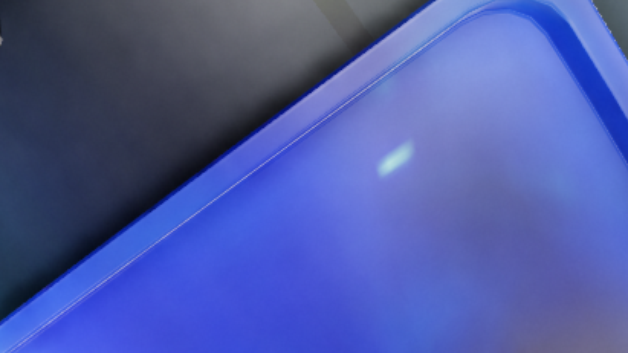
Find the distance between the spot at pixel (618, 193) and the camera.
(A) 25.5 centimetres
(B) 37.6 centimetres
A
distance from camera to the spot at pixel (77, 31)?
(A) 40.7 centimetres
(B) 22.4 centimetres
B
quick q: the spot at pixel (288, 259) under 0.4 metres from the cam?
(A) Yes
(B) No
A
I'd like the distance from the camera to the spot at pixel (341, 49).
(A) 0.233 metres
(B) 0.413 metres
A
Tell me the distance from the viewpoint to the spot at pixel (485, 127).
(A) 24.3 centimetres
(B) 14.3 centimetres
A
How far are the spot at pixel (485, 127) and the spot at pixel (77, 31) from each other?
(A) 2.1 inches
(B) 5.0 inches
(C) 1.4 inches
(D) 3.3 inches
B
